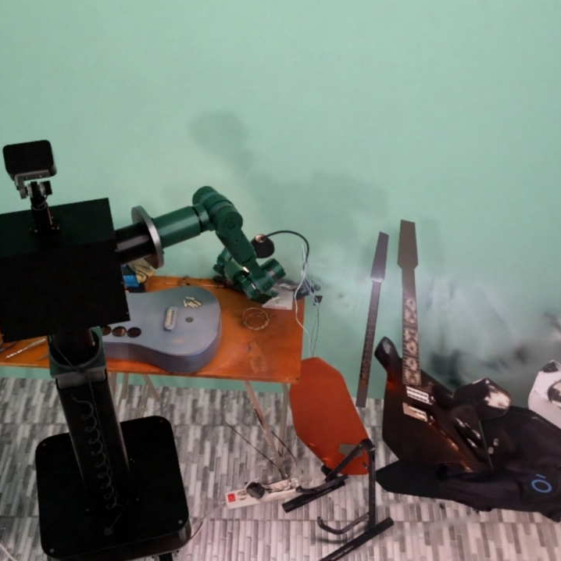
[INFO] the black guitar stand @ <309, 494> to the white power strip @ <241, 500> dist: 0.26 m
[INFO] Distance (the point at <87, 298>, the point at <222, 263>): 0.68 m
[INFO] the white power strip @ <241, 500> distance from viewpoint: 3.26 m
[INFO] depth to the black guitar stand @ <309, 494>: 3.29 m
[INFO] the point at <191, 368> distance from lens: 2.88 m
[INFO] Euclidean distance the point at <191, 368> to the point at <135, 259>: 0.75 m
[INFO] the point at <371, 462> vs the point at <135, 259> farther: the point at <371, 462>
